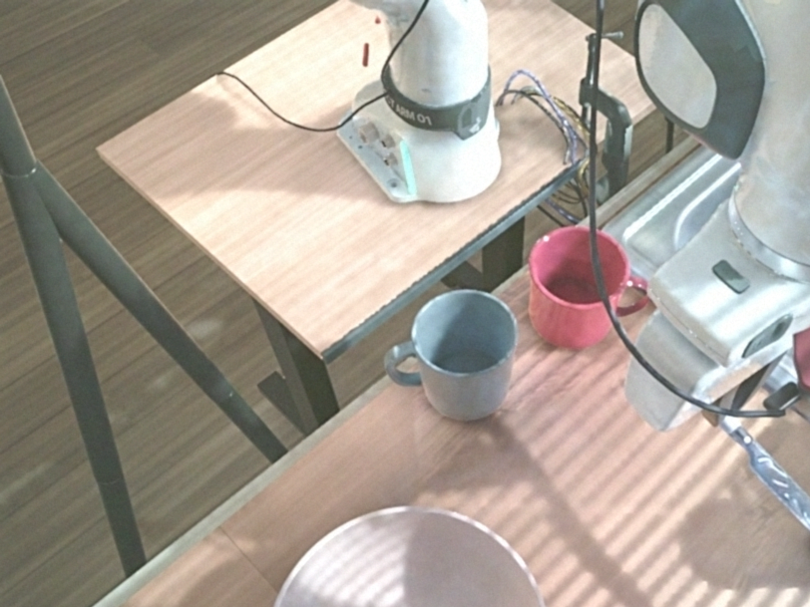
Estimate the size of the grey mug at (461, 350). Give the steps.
Physical span ≈ 10.7 cm
Edge pixels: (430, 400), (496, 298)
Apparent span = √((496 - 430)² + (400 - 298)²) = 121 px
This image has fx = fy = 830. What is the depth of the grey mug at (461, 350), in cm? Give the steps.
Depth = focal length · physical span / apparent span = 830 · 10.7 / 121 = 73.4 cm
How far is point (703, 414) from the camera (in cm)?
60.9
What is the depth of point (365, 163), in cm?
105.3
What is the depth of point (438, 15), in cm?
80.5
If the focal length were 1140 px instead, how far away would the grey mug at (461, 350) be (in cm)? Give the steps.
Depth = focal length · physical span / apparent span = 1140 · 10.7 / 121 = 100.8 cm
